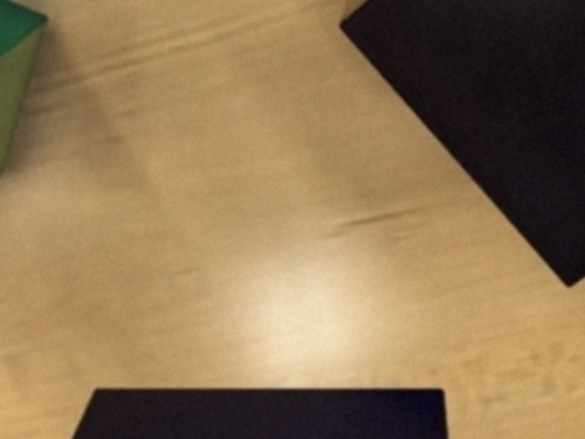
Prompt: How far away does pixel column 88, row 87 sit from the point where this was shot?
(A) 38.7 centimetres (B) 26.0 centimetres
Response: B

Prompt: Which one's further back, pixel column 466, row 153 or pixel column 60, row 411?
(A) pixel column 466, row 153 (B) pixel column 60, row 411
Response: B

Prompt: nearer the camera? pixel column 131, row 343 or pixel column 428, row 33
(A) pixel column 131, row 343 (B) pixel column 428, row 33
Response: B

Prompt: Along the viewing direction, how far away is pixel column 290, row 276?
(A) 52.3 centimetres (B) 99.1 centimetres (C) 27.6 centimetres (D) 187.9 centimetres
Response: C

